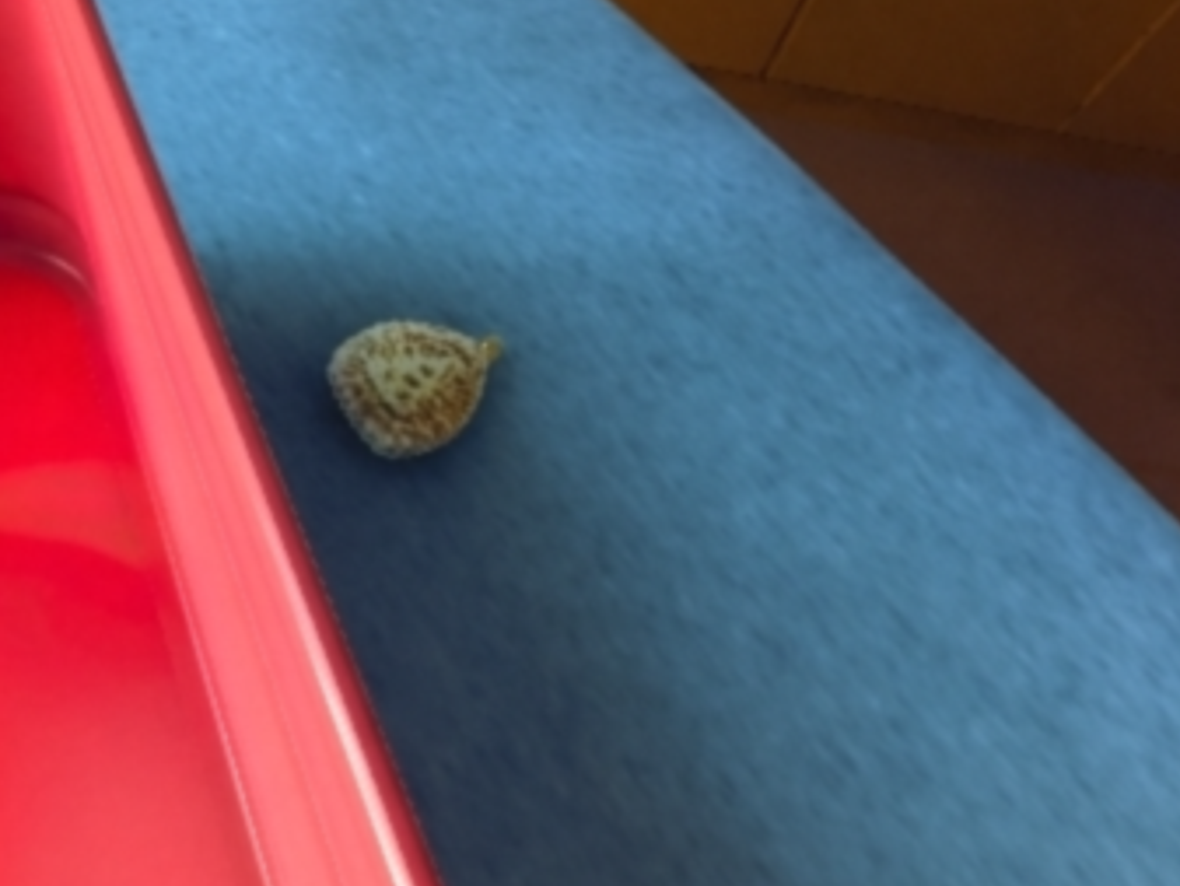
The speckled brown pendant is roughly 22 millimeters across.
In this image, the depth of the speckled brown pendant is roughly 127 millimeters.
